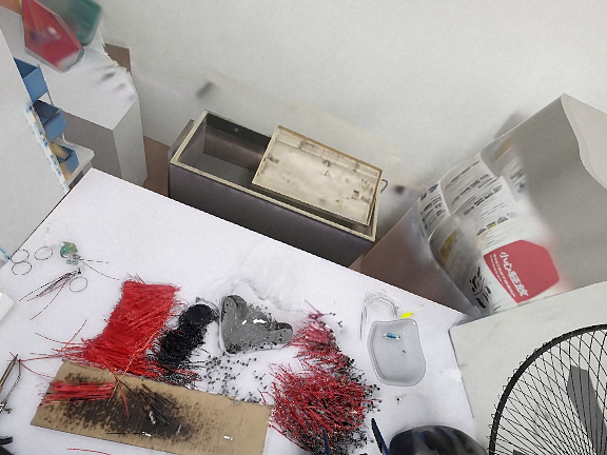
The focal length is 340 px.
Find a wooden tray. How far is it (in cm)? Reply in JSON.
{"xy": [306, 172], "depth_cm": 121.5}
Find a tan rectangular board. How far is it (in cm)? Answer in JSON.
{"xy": [221, 420], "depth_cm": 68.0}
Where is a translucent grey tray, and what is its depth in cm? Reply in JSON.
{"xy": [387, 367], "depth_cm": 85.2}
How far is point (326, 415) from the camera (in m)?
0.729
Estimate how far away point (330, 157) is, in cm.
126.1
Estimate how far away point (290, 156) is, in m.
1.215
